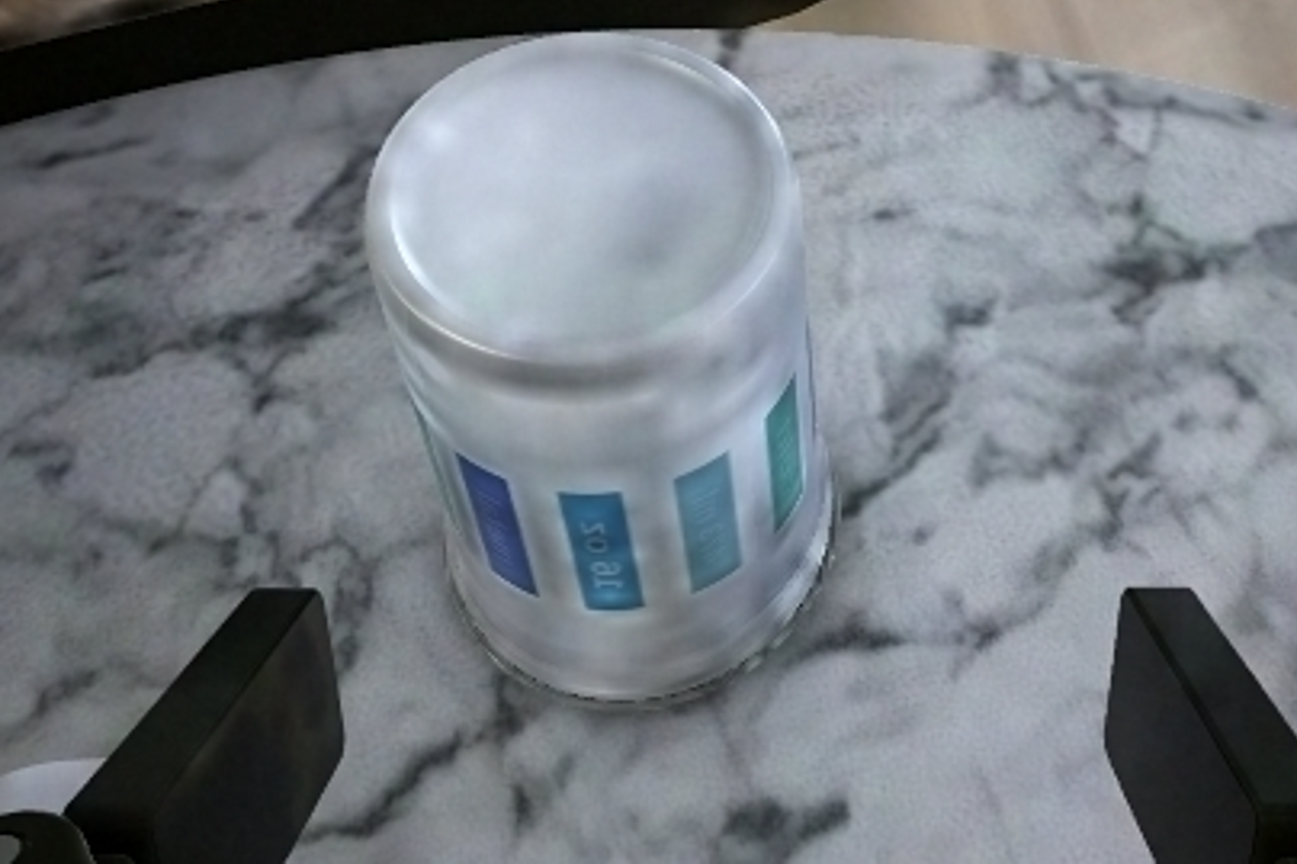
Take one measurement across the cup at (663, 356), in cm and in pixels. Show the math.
True size ≈ 6.6 cm
Edge pixels: (417, 418), (808, 321)
Size in the image = √((808 − 417)² + (418 − 321)²) = 403 px
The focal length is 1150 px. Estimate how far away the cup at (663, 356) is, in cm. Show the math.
Distance = focal length × true size ÷ size in the image = 1150 × 6.6 ÷ 403 = 18.8 cm
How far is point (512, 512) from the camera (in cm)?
19.8
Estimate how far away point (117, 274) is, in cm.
31.6
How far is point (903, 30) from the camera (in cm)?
141.6
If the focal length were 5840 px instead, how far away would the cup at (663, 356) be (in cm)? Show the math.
Distance = focal length × true size ÷ size in the image = 5840 × 6.6 ÷ 403 = 95.6 cm
